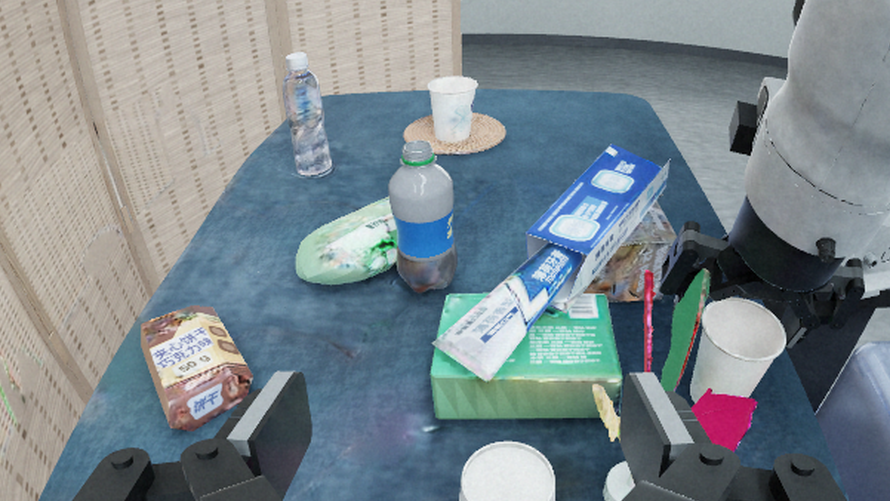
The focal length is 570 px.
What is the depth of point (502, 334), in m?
0.427
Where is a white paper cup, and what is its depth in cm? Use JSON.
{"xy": [445, 97], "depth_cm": 77.0}
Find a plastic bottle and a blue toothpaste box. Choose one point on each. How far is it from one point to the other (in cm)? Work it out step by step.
Plastic bottle: pixel (425, 202), depth ≈ 49.9 cm
Blue toothpaste box: pixel (585, 218), depth ≈ 49.6 cm
Offset across the image ≈ 14.2 cm
Depth offset = 49.9 - 49.6 = 0.3 cm
Straight-line distance = sqrt(offset across the image^2 + depth offset^2) = sqrt(14.2^2 + 0.3^2) = 14.2 cm
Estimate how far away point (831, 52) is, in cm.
19.2
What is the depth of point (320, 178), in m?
0.761
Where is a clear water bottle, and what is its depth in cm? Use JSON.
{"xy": [311, 111], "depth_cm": 70.5}
